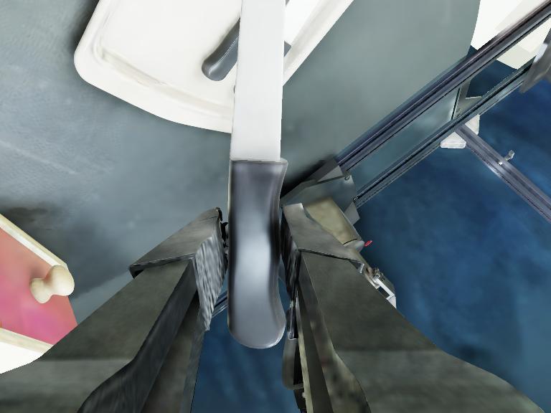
From the viewpoint of this photo, the knife at (x=248, y=201) is 9.0 centimetres away.
Ranking the surface at (x=488, y=76) and the surface at (x=308, y=199) by depth, the farther comes out as the surface at (x=488, y=76).
The distance from the camera to the surface at (x=364, y=342) comes out to 5.3 centimetres.
A straight line from the knife at (x=248, y=201) to the surface at (x=251, y=1) would be 4.7 centimetres long.
The range from the camera to the surface at (x=166, y=291) is 6.8 centimetres.
As far as I can tell, the surface at (x=251, y=1) is 8.2 centimetres from the camera.
Between the surface at (x=262, y=173) and the surface at (x=149, y=64), the one that comes first in depth is the surface at (x=262, y=173).
The surface at (x=166, y=291) lies at a distance from the surface at (x=488, y=76) of about 77.5 centimetres.
